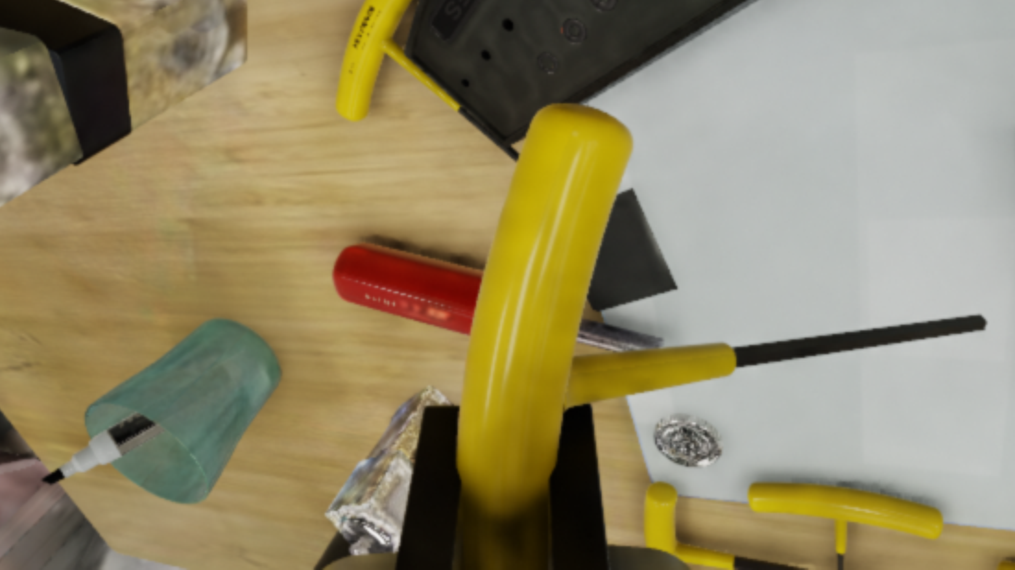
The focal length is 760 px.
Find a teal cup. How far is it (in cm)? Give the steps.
Position in the image: (211, 410)
Edge pixels: (156, 360), (230, 458)
Size in the image = sqrt((230 - 156)^2 + (458 - 360)^2) = 123 px
True size: about 6.6 cm
Depth = focal length * true size / size in the image = 760 * 6.6 / 123 = 40.8 cm
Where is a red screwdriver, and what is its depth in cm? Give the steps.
Position in the image: (366, 281)
Edge pixels: (398, 315), (413, 254)
Size in the image = sqrt((413 - 398)^2 + (315 - 254)^2) = 63 px
True size: about 2.8 cm
Depth = focal length * true size / size in the image = 760 * 2.8 / 63 = 33.8 cm
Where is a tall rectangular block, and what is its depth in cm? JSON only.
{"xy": [23, 72], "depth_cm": 22.9}
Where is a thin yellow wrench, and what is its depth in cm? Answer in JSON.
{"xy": [796, 502], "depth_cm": 34.5}
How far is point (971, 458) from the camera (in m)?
0.313
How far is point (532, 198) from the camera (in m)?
0.096
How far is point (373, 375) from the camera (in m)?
0.430
